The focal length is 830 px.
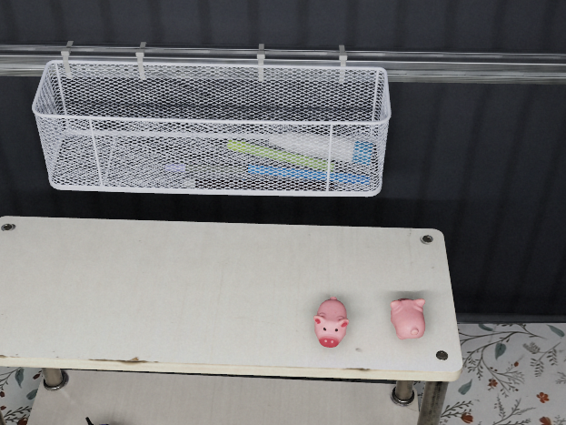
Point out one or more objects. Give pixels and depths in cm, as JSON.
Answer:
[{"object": "pink toy", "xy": [403, 308], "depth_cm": 79.6}, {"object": "white mesh basket", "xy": [386, 105], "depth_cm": 93.0}]

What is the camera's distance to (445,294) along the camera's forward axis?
845mm

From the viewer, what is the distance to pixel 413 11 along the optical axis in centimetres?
94.3

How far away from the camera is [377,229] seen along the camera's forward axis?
0.917 m

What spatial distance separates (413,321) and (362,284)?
3.43 inches

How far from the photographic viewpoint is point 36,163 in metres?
1.111

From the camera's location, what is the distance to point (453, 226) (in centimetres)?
118.5

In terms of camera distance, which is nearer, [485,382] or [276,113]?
[276,113]

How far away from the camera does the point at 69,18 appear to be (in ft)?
3.140

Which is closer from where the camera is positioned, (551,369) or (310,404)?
(310,404)

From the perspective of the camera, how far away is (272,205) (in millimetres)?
1163

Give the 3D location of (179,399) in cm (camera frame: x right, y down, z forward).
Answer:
(-13.5, 24.3, 108.6)

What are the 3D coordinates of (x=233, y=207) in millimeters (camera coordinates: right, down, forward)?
(-70, -6, 1168)

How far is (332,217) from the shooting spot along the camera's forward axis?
1.177 meters

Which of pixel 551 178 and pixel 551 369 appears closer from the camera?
pixel 551 178

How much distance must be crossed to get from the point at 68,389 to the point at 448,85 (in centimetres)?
62.6

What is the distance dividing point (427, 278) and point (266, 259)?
16.9cm

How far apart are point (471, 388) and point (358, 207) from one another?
0.996 feet
